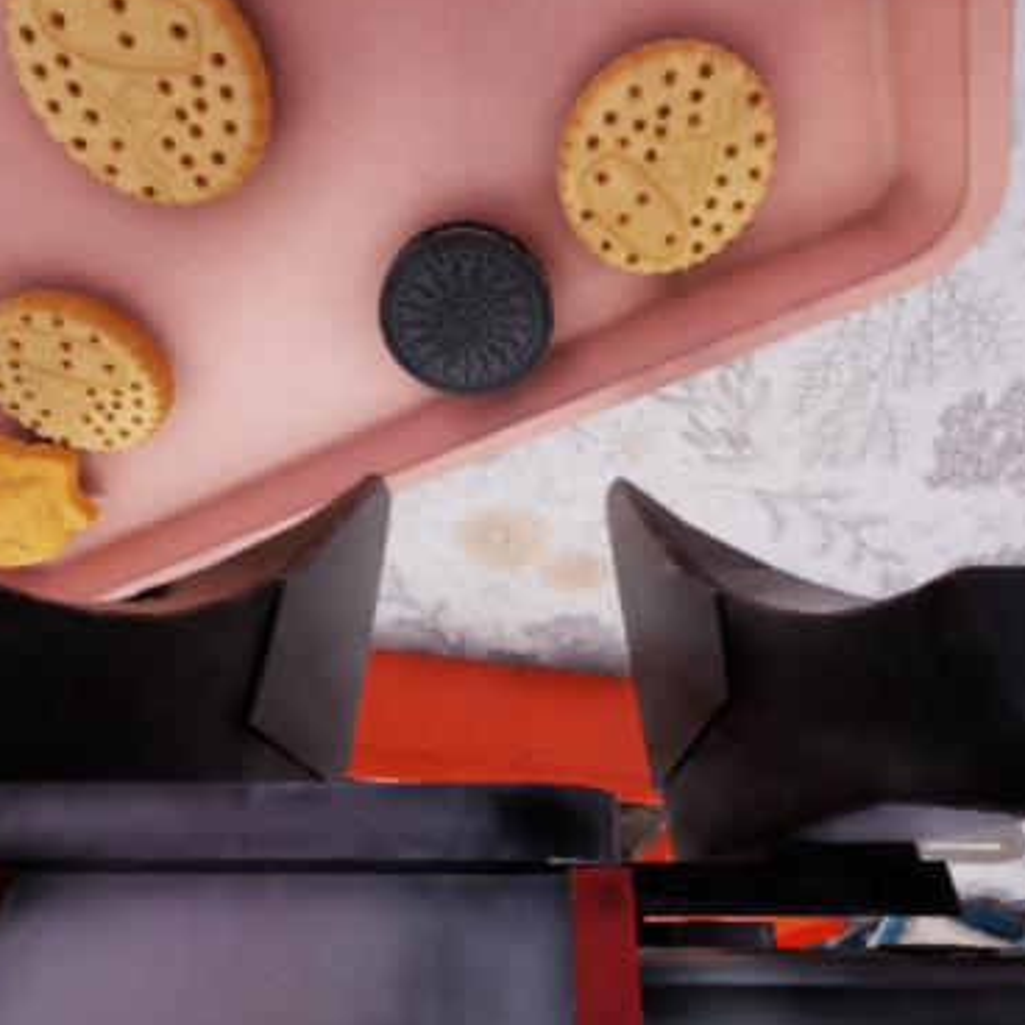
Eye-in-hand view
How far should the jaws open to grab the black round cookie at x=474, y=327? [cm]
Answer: 4
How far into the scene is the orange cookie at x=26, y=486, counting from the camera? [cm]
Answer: 19
